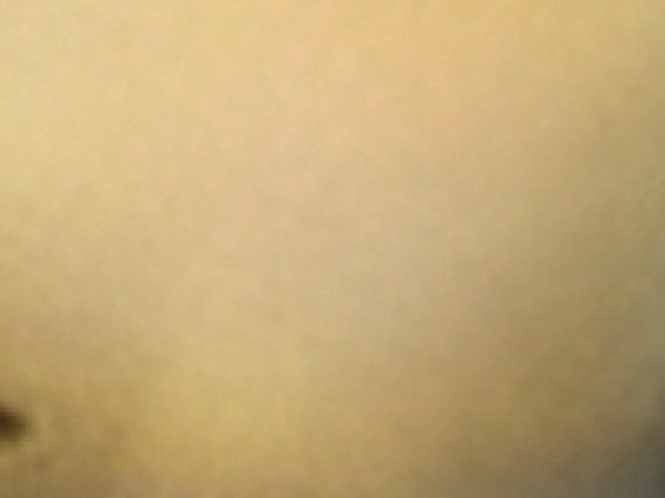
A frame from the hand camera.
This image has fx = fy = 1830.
[INFO] distance camera to the surface at (452, 220): 5.3 inches
[INFO] the surface at (123, 290) depth: 5.4 inches
[INFO] the surface at (178, 46) distance from lens: 5.1 inches
